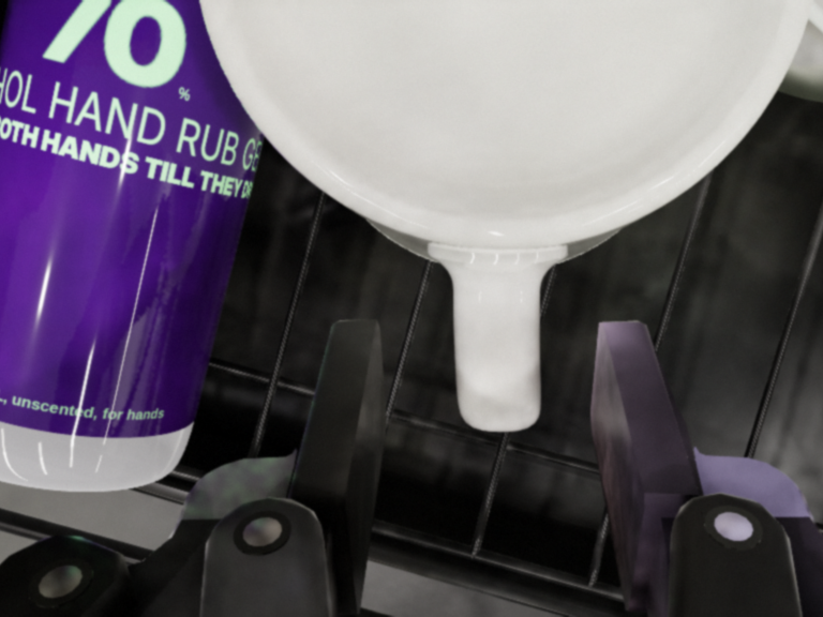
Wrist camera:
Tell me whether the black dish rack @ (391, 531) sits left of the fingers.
Yes.
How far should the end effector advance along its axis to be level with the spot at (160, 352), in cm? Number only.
1.7
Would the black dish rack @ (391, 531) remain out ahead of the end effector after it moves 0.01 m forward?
Yes.
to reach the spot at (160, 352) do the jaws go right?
No.
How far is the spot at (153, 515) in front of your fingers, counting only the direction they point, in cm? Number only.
6.4
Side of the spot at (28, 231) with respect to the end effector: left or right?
left
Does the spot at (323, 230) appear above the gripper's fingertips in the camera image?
Yes.
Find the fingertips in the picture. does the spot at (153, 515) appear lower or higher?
Lower.
